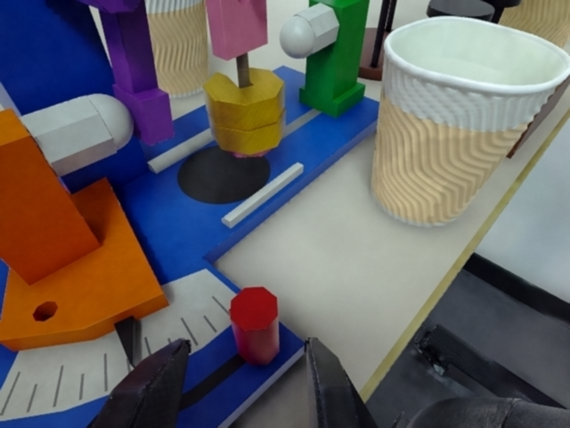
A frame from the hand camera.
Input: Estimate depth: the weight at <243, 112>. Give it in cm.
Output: 15.2 cm.
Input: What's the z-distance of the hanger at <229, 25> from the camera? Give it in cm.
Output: 13.3 cm.
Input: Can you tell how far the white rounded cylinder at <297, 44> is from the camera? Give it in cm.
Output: 18.5 cm.
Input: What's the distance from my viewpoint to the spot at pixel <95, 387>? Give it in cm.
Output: 12.0 cm.
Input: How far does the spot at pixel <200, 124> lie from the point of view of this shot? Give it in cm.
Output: 23.3 cm.
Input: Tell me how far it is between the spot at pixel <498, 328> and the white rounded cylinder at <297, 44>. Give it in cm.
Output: 105.5 cm.
